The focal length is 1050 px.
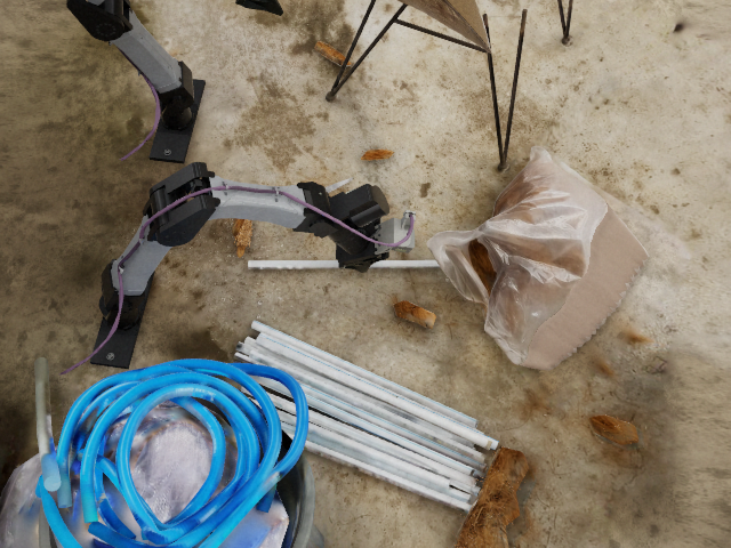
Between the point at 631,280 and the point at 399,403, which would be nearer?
the point at 399,403

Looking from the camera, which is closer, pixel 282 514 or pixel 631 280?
pixel 282 514

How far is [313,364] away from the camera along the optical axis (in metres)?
1.934

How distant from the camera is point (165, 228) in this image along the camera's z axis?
170.0 cm

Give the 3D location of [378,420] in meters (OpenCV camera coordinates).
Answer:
(0.024, 0.266, 1.905)

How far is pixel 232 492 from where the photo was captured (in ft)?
5.339

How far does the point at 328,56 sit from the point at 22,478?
1.075m

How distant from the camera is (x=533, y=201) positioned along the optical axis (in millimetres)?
1953

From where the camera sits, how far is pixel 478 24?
1.712 metres

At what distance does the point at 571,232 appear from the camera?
1924 millimetres

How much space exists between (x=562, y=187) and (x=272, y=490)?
2.569ft

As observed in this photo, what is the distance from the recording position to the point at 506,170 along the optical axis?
2.147 meters

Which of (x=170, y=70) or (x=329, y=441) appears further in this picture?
(x=170, y=70)

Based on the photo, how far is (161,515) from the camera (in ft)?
5.401

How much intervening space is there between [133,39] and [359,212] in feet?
1.772

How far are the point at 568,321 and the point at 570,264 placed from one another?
104mm

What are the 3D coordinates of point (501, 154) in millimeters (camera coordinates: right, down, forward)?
(276, -242, 2126)
